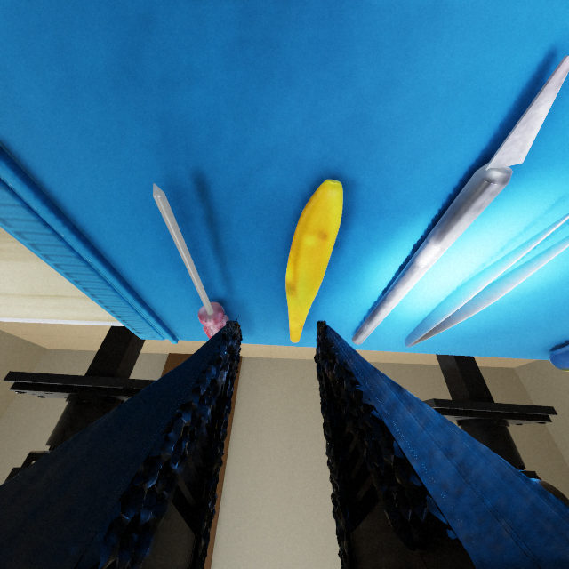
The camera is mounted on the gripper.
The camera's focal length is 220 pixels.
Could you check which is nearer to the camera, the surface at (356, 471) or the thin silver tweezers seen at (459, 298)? the surface at (356, 471)
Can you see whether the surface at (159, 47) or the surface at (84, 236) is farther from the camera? the surface at (84, 236)
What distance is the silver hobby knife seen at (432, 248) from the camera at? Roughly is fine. roughly 8 centimeters
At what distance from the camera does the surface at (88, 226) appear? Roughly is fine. roughly 8 centimeters
